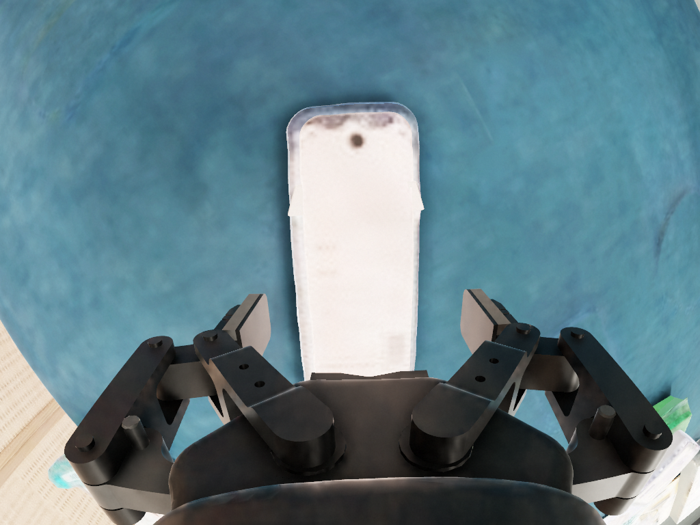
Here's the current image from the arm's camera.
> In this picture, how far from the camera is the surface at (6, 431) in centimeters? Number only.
50.6
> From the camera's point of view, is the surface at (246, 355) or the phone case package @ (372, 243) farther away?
phone case package @ (372, 243)
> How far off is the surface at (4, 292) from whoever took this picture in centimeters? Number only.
20.7
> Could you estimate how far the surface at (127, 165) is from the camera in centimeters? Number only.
18.0
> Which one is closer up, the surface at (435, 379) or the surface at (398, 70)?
surface at (435, 379)
